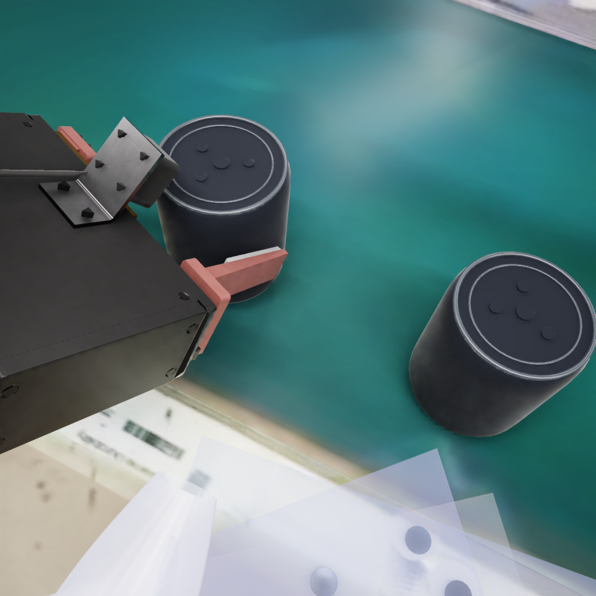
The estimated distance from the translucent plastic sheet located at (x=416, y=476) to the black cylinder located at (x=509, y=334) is 9.2 centimeters.
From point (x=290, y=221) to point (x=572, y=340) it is 19.4 centimeters.
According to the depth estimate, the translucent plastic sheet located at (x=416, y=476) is 29.7 centimeters from the camera.
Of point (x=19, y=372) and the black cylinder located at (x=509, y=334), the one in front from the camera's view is point (x=19, y=372).
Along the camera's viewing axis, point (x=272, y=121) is 43.0 centimeters out.
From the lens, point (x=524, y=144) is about 43.6 centimeters away.
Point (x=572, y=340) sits 25.6 centimeters from the camera.
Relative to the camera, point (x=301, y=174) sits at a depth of 40.5 centimeters.
